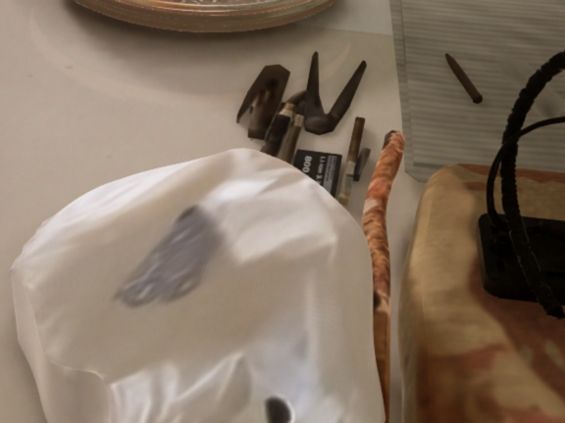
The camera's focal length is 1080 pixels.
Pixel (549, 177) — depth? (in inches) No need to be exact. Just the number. 31
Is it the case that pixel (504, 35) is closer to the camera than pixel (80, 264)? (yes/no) No
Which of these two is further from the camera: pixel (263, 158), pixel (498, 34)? pixel (498, 34)
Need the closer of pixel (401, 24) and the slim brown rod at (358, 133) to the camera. slim brown rod at (358, 133)
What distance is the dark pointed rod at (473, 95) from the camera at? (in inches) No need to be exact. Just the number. 37
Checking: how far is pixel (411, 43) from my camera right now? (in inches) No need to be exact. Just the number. 40
